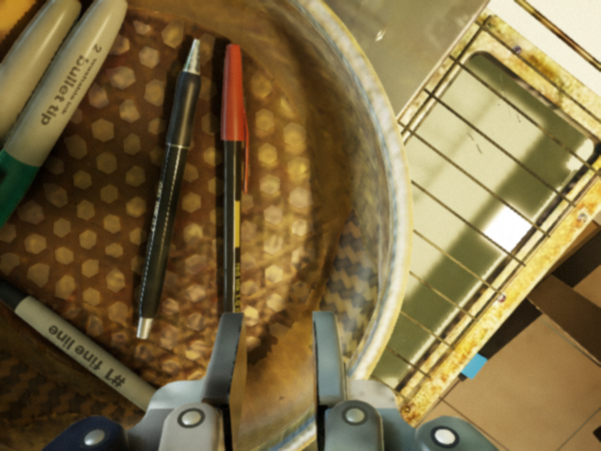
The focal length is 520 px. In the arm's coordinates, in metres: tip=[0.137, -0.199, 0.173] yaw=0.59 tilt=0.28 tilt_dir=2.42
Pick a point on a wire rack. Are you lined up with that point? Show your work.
Wire rack: at (542, 240)
Going straight down, the gripper lands at: (303, 260)
Gap right in the image ~ 0.161 m
Gap up in the image ~ -0.014 m (measured in the arm's xy plane; from this camera angle, the point appears above the landing spot)
Image right, in the arm's axes = (cos(yaw), sin(yaw)) = (cos(0.59), sin(0.59)) = (0.831, 0.556)
Image up, in the arm's axes = (-sin(yaw), cos(yaw)) = (-0.556, 0.831)
Move = gap right * image right + gap up * image up = 0.161 * (0.831, 0.556) + (-0.014) * (-0.556, 0.831) = (0.142, 0.078) m
Goal = tip + move = (0.137, -0.199) + (0.142, 0.078) = (0.279, -0.121) m
Distance to move = sqrt(0.142**2 + 0.078**2) = 0.162 m
Lined up (within 0.02 m)? 0.162 >= 0.02, so no
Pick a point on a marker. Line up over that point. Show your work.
Marker: at (76, 59)
Going straight down, the gripper lands at: (303, 260)
Gap right in the image ~ -0.098 m
Gap up in the image ~ 0.093 m
Image right, in the arm's axes = (cos(yaw), sin(yaw)) = (cos(0.59), sin(0.59)) = (0.831, 0.556)
Image up, in the arm's axes = (-sin(yaw), cos(yaw)) = (-0.556, 0.831)
Move = gap right * image right + gap up * image up = -0.098 * (0.831, 0.556) + 0.093 * (-0.556, 0.831) = (-0.133, 0.023) m
Goal = tip + move = (0.137, -0.199) + (-0.133, 0.023) = (0.004, -0.176) m
Distance to move = sqrt((-0.133)**2 + 0.023**2) = 0.135 m
Lined up already (within 0.02 m)? 0.135 >= 0.02, so no
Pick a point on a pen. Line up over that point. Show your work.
Pen: at (149, 310)
Going straight down, the gripper lands at: (303, 260)
Gap right in the image ~ -0.073 m
Gap up in the image ~ -0.023 m
Image right, in the arm's axes = (cos(yaw), sin(yaw)) = (cos(0.59), sin(0.59)) = (0.831, 0.556)
Image up, in the arm's axes = (-sin(yaw), cos(yaw)) = (-0.556, 0.831)
Move = gap right * image right + gap up * image up = -0.073 * (0.831, 0.556) + (-0.023) * (-0.556, 0.831) = (-0.048, -0.060) m
Goal = tip + move = (0.137, -0.199) + (-0.048, -0.060) = (0.089, -0.259) m
Distance to move = sqrt((-0.048)**2 + (-0.060)**2) = 0.077 m
Lined up already (within 0.02 m)? 0.077 >= 0.02, so no
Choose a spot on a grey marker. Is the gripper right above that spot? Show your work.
Grey marker: at (110, 369)
Going straight down, the gripper lands at: (303, 260)
Gap right in the image ~ -0.094 m
Gap up in the image ~ -0.053 m
Image right, in the arm's axes = (cos(yaw), sin(yaw)) = (cos(0.59), sin(0.59)) = (0.831, 0.556)
Image up, in the arm's axes = (-sin(yaw), cos(yaw)) = (-0.556, 0.831)
Move = gap right * image right + gap up * image up = -0.094 * (0.831, 0.556) + (-0.053) * (-0.556, 0.831) = (-0.049, -0.096) m
Goal = tip + move = (0.137, -0.199) + (-0.049, -0.096) = (0.088, -0.295) m
Distance to move = sqrt((-0.049)**2 + (-0.096)**2) = 0.108 m
Lined up (within 0.02 m)? 0.108 >= 0.02, so no
